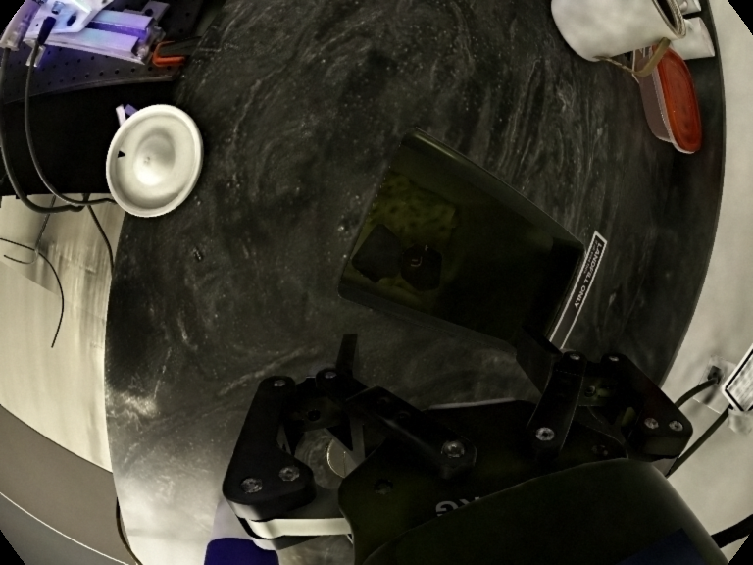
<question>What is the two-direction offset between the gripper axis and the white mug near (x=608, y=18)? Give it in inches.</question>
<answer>7.3 inches right, 10.8 inches up</answer>
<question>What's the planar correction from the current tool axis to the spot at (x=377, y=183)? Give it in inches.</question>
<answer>1.4 inches left, 3.3 inches up</answer>
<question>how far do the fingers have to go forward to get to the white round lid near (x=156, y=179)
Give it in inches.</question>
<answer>Around 1.2 inches</answer>
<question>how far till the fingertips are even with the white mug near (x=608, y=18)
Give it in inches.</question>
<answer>Around 2.7 inches</answer>
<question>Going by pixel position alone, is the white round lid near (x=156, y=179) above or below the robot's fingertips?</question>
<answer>Above</answer>
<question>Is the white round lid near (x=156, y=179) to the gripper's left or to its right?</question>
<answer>Left</answer>
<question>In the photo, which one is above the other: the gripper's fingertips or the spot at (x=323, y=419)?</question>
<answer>The gripper's fingertips</answer>
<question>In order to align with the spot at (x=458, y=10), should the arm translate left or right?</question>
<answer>Right</answer>
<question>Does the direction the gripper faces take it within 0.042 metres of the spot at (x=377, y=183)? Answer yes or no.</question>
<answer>No</answer>
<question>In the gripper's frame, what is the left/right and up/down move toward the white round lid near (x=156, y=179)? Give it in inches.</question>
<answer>7.6 inches left, 3.9 inches up</answer>
